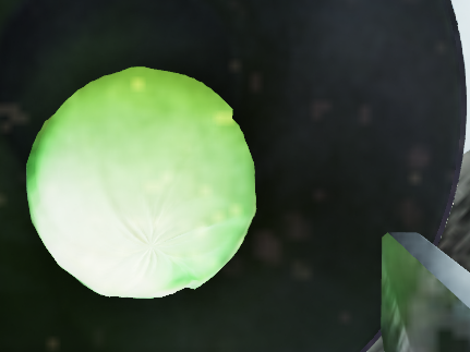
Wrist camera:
Operator: In the real world, how wide is the toy cabbage at (182, 196)? Give it in cm.
Robot: 5.7
Operator: What's the depth to the toy cabbage at (182, 196)? Give it in cm.
Robot: 15.8
